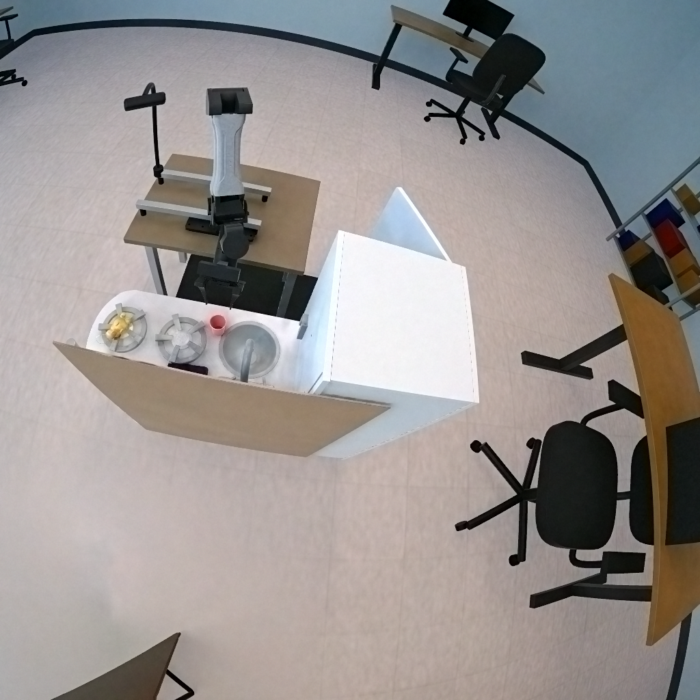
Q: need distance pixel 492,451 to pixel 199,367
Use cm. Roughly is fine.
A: 126 centimetres
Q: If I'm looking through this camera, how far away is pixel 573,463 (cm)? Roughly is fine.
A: 112 centimetres
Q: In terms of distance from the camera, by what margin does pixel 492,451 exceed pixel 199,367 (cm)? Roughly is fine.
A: 63 centimetres
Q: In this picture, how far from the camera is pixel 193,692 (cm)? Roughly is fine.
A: 81 centimetres
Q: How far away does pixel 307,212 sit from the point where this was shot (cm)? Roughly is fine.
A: 105 centimetres
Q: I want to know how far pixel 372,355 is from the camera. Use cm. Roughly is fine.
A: 59 centimetres
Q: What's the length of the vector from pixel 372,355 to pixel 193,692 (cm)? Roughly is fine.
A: 140 centimetres
